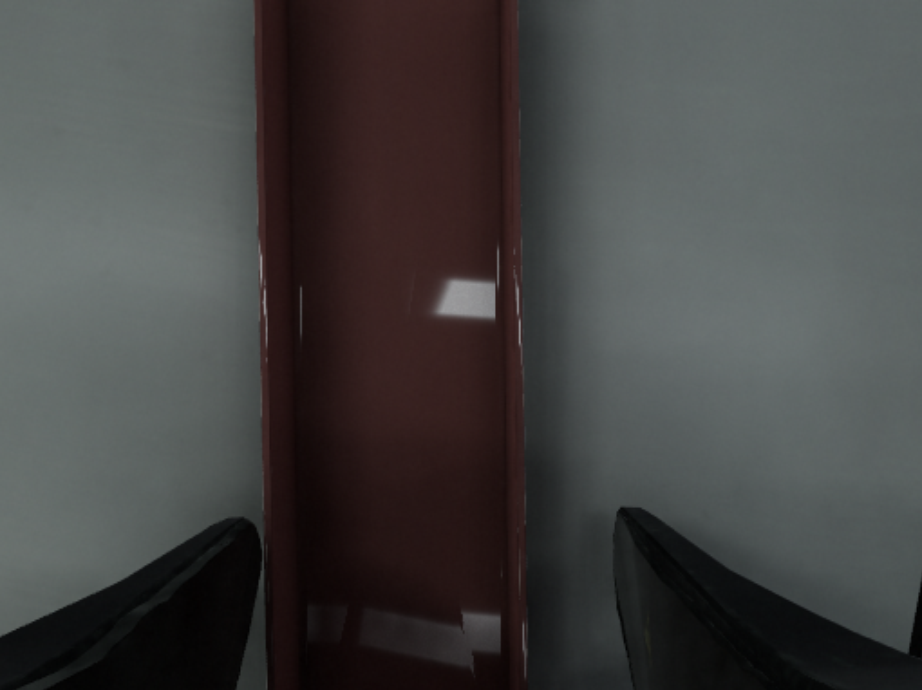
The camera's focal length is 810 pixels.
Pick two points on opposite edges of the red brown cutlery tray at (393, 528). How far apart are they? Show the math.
True span ≈ 4.6 cm
Opposite edges: (262, 434), (524, 431)
Apparent span = √((524 - 262)² + (434 - 431)²) = 262 px
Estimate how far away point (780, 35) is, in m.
0.164
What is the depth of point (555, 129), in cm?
16.5
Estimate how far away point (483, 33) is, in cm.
16.2
